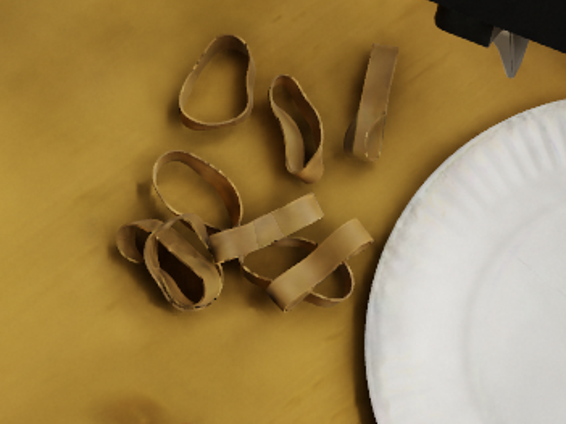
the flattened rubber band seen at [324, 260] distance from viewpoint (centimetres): 80.9
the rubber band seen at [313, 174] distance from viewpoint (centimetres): 83.2
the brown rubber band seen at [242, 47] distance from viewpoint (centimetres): 85.6
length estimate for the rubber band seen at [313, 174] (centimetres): 5.3
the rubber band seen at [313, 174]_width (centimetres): 1.8
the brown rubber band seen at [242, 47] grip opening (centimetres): 3.2
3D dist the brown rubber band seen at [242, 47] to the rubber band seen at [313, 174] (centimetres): 7.3
